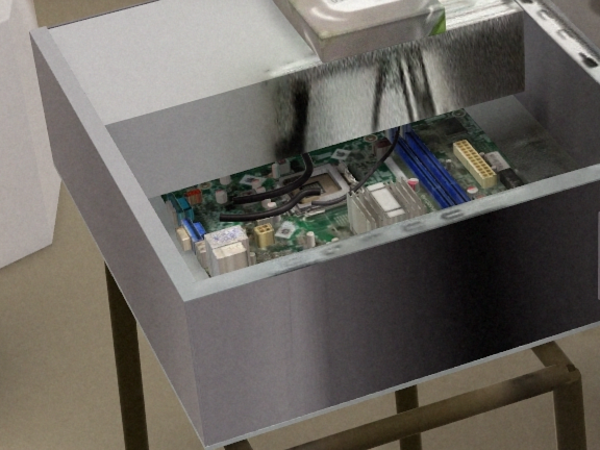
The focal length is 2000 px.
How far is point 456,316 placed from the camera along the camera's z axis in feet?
4.137

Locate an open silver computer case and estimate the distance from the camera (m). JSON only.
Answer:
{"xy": [281, 336], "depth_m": 1.217}

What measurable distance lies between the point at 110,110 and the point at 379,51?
0.632 feet

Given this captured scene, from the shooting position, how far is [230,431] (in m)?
1.243

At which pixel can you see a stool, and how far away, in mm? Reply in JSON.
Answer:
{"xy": [570, 404], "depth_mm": 1295}

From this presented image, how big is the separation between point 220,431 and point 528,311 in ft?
0.699

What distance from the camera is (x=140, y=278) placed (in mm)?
1296

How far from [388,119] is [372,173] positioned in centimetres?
4.4

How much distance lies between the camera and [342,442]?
124.8 cm

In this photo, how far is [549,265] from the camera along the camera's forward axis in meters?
1.267

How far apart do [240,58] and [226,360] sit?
273mm

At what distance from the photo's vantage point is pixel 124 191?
4.177ft

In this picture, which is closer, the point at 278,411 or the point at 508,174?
the point at 278,411

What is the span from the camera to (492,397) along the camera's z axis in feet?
4.175

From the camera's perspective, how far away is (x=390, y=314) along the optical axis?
1239 mm

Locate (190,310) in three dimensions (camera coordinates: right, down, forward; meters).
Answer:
(-0.065, 0.051, 1.180)

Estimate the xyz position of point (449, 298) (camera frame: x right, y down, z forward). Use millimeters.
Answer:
(93, 46, 1251)

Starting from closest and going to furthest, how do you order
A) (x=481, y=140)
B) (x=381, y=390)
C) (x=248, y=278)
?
1. (x=248, y=278)
2. (x=381, y=390)
3. (x=481, y=140)

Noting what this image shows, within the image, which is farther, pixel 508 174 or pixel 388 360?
pixel 508 174
